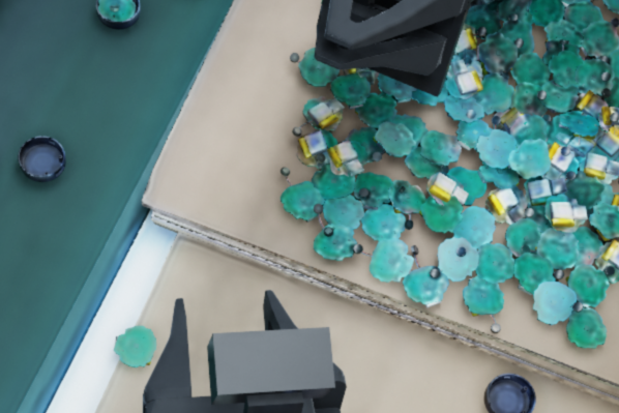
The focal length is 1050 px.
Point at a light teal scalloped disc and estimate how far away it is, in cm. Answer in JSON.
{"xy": [561, 257], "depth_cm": 63.4}
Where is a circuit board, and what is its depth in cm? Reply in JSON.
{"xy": [134, 341], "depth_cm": 62.7}
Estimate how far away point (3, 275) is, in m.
0.66
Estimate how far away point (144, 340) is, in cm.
62.9
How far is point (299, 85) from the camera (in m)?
0.67
